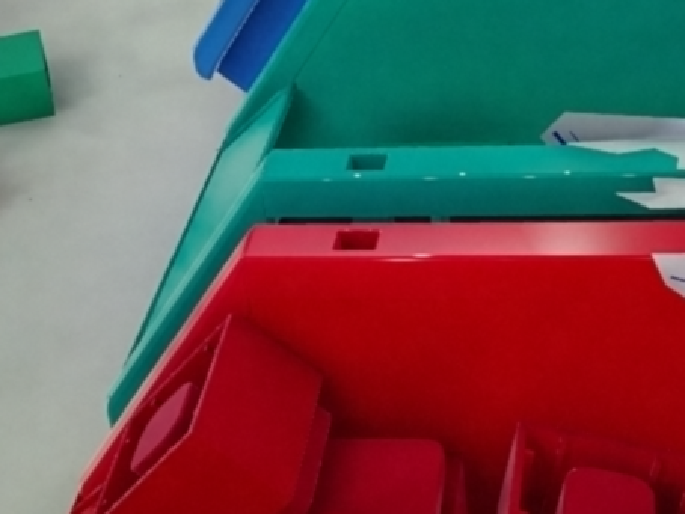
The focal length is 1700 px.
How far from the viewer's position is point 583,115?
28.8cm

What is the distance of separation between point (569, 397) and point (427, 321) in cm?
2.6

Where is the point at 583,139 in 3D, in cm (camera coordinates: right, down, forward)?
(4.1, -2.0, 29.1)

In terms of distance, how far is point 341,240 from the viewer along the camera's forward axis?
0.905ft

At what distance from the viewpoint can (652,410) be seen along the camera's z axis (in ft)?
0.901

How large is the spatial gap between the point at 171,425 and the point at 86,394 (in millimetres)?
126

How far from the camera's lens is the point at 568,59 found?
38.9 centimetres

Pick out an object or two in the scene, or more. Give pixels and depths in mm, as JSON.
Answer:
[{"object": "small green block", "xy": [26, 89], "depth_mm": 500}]

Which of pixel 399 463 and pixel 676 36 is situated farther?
pixel 676 36

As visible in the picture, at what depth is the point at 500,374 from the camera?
27.6 centimetres

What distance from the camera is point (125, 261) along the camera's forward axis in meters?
0.432

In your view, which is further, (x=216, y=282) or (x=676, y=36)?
(x=676, y=36)

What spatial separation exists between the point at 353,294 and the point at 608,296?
4.0cm

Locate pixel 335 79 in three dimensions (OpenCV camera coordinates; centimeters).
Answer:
(-0.2, -4.2, 40.1)

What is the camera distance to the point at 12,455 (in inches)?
14.50

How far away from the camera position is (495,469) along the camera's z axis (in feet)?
0.940

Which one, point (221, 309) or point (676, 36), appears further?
point (676, 36)

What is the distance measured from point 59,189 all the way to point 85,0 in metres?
0.130
